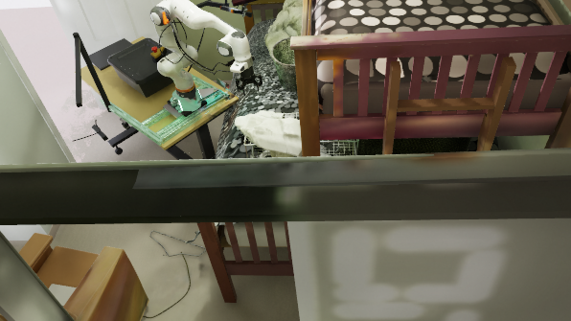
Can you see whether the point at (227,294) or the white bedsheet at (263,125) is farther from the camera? The point at (227,294).
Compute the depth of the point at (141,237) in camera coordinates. 3.39m.
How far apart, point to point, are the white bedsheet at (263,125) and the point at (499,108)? 1.05m.
